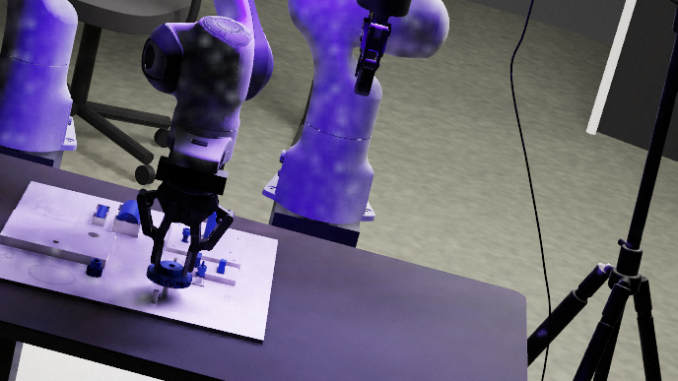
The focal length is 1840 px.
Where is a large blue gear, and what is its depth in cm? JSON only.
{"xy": [167, 268], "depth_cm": 247.6}
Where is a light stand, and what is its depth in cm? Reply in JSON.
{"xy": [603, 340], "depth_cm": 275.4}
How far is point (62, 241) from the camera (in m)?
2.555
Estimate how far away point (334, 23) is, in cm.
285.6
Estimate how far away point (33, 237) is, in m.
2.543
